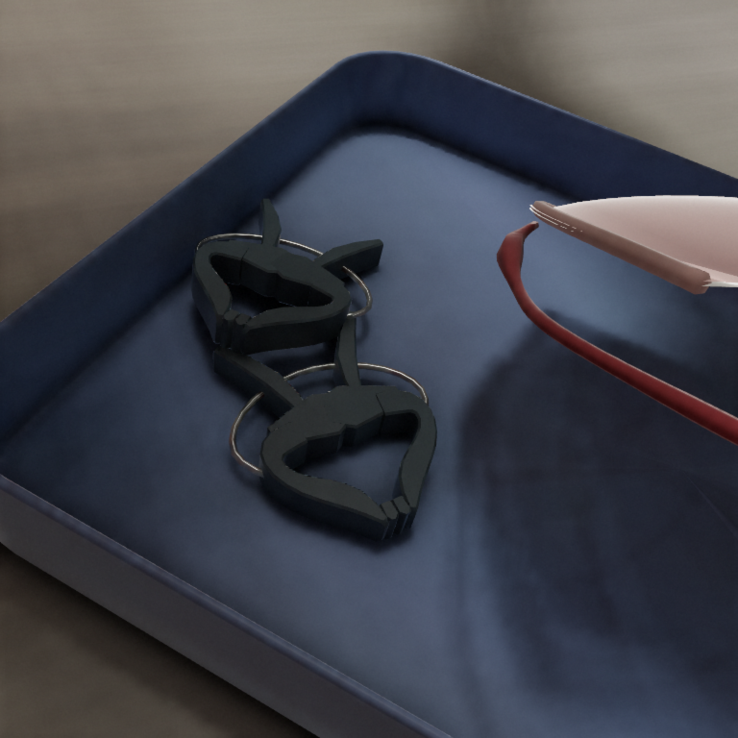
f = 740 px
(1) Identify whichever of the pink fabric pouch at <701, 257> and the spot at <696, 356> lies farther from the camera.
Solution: spot at <696, 356>
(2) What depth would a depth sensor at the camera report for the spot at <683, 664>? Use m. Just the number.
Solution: 0.144
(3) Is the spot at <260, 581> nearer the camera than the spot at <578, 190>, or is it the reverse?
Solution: spot at <260, 581>
